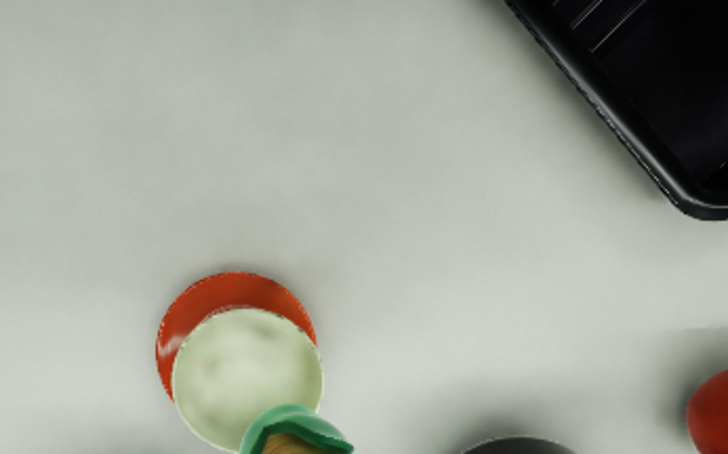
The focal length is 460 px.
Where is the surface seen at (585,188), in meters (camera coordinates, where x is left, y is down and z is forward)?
(-0.126, -0.018, 0.315)

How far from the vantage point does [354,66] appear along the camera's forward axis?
0.284 m

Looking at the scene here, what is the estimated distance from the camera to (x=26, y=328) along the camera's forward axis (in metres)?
0.244

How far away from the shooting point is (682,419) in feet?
1.094

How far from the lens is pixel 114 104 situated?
0.839 feet

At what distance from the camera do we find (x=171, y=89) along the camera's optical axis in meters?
0.263

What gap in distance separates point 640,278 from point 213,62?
0.291 meters

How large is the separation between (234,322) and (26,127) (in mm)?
164

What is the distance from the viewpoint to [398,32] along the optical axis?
0.289 metres

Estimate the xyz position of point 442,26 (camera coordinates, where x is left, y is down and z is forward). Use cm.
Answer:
(-3.7, -10.9, 29.4)

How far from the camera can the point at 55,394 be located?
0.813ft

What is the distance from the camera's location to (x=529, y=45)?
30.5 centimetres

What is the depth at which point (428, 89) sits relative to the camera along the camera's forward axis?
29.3 cm

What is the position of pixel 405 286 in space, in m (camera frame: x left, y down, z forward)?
(-0.020, 0.040, 0.293)
